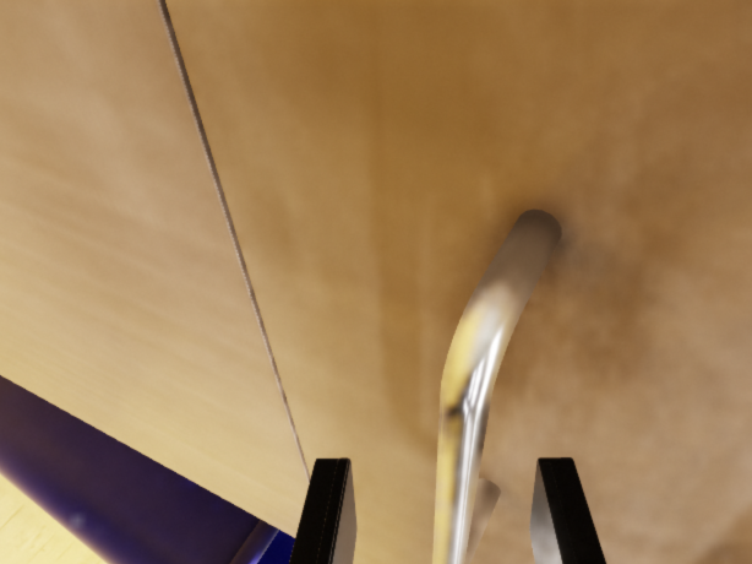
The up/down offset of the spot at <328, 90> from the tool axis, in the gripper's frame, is eight centimetres up.
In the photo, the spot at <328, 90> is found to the left of the gripper.
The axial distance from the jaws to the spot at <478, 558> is six centimetres.
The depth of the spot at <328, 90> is ten centimetres.
